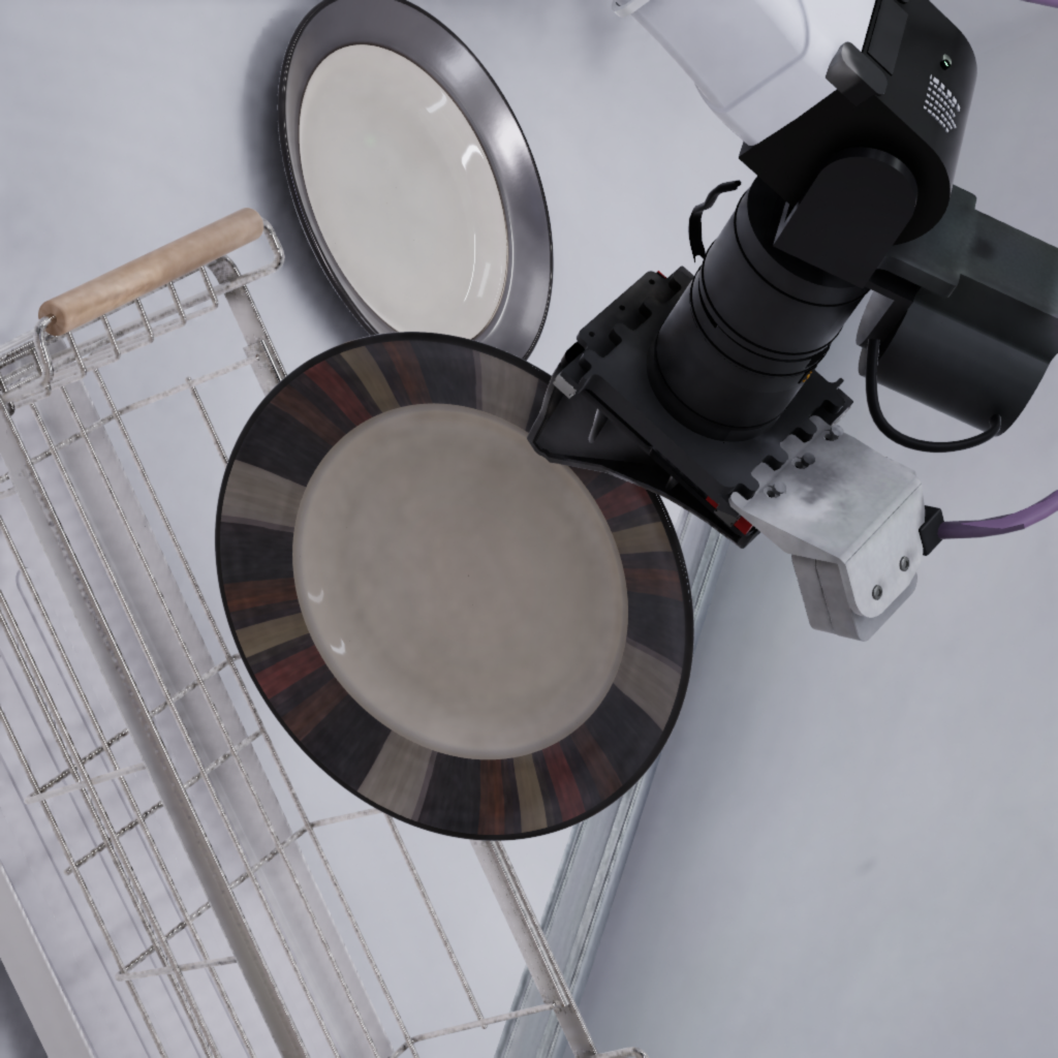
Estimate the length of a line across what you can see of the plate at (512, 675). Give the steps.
Real size ~ 22.7 cm
Edges: (270, 390), (630, 788)
Size in the image = sqrt((630 - 270)**2 + (788 - 390)**2) = 537 px
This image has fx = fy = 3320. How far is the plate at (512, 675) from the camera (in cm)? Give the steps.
Depth = focal length * real size / size in the image = 3320 * 22.7 / 537 = 140.3 cm
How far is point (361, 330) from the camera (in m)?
1.77
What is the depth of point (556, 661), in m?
1.41
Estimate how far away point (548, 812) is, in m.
1.41
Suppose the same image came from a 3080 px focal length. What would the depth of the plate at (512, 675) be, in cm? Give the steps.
Depth = focal length * real size / size in the image = 3080 * 22.7 / 537 = 130.2 cm
